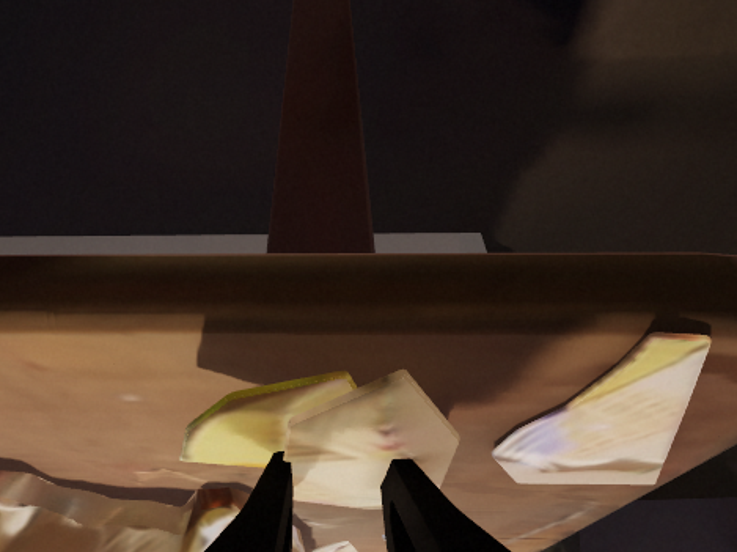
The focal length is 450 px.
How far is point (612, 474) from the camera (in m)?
0.157
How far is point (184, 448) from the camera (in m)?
0.102
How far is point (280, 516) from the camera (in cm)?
8.1
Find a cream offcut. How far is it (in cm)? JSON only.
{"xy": [365, 420], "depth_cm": 8.6}
